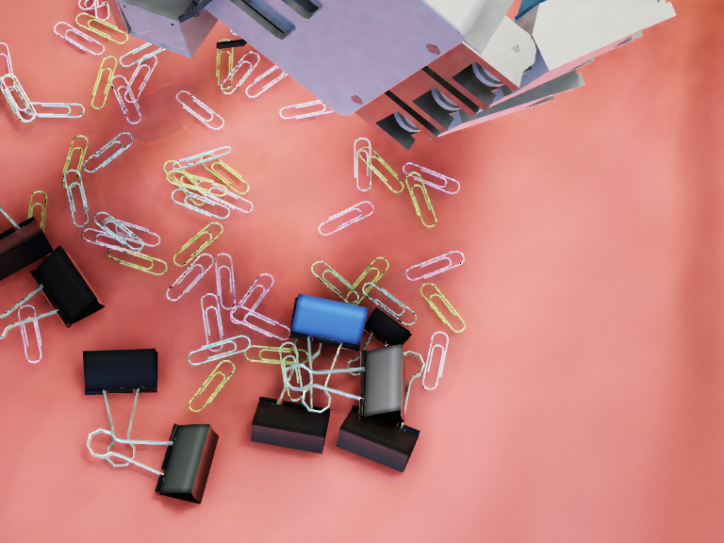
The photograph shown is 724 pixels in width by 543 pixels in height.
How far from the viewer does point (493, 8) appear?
578 mm

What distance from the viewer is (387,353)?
0.699 metres

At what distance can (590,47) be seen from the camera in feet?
1.940

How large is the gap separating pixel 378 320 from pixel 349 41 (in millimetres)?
151

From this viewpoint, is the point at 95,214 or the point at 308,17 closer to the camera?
the point at 308,17

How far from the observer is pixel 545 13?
587 mm

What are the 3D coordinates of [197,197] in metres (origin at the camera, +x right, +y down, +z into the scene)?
(-0.072, -0.032, 0.737)

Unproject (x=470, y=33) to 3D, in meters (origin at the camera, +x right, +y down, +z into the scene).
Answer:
(0.037, -0.080, 0.573)

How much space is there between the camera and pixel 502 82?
578 millimetres

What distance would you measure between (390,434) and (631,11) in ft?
0.655

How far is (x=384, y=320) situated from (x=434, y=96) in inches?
5.03

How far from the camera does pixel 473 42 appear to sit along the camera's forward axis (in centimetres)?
57.2

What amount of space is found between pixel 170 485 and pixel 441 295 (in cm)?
14.2

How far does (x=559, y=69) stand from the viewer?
1.962ft

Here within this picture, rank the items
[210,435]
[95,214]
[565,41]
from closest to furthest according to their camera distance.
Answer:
[565,41] < [210,435] < [95,214]

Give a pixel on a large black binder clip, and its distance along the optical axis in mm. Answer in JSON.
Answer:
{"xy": [201, 444], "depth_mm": 680}

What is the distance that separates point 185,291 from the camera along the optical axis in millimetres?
720

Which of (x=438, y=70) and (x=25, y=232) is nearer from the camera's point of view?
(x=438, y=70)
